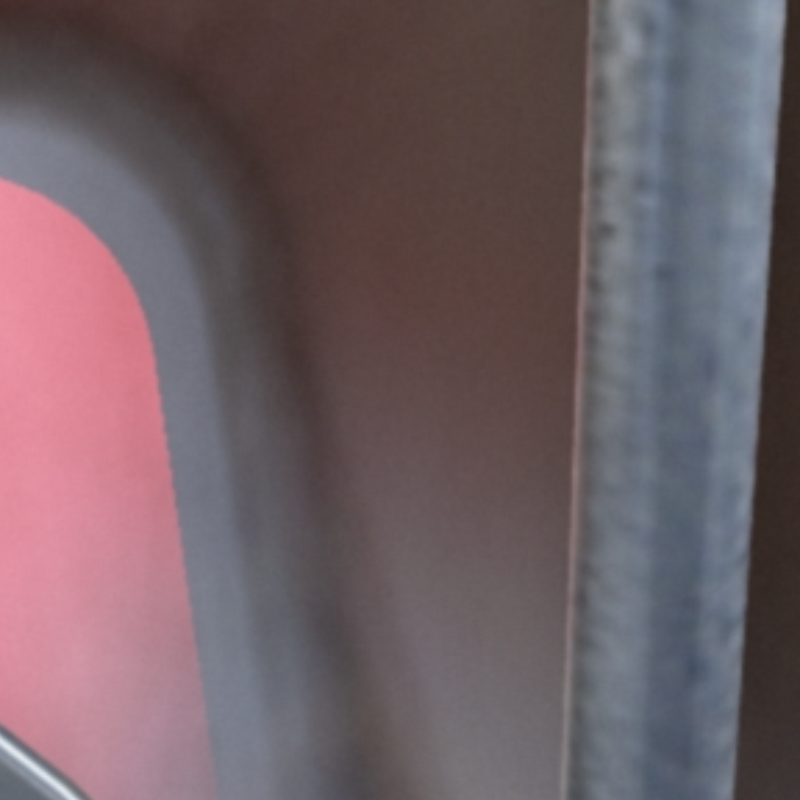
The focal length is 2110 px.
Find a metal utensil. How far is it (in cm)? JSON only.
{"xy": [673, 181], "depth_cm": 14.1}
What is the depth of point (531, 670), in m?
0.216
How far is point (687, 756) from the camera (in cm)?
15.6
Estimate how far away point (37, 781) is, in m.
0.205
